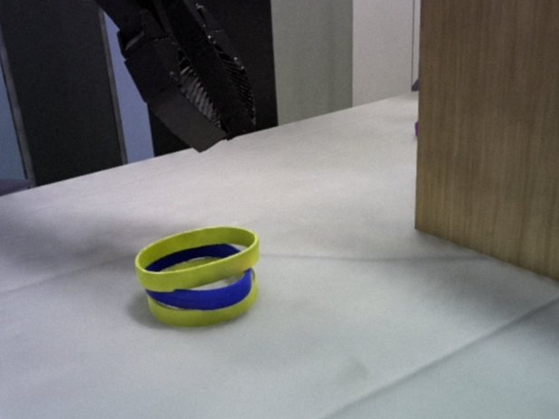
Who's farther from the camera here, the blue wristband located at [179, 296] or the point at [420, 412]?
blue wristband located at [179, 296]
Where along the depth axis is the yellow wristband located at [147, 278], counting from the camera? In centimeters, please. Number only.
31.0
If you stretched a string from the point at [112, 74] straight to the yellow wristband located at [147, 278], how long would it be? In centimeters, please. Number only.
148.9
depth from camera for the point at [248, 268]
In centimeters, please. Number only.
32.1
